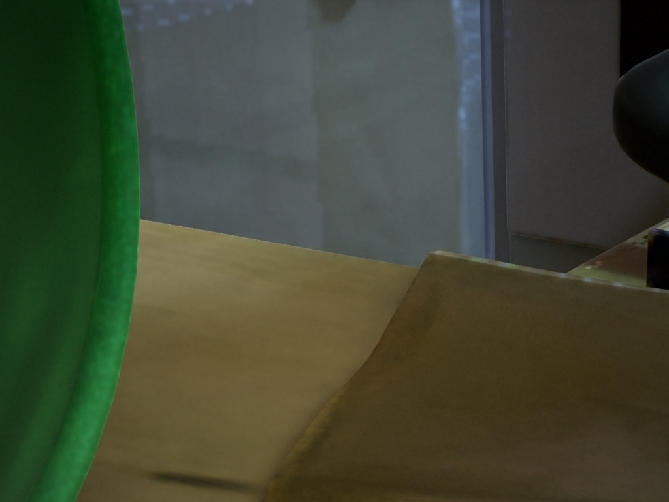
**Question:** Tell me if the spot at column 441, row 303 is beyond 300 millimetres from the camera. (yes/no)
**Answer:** yes

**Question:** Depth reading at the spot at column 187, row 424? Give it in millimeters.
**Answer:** about 384 millimetres

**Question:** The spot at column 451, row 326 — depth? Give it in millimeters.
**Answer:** about 416 millimetres

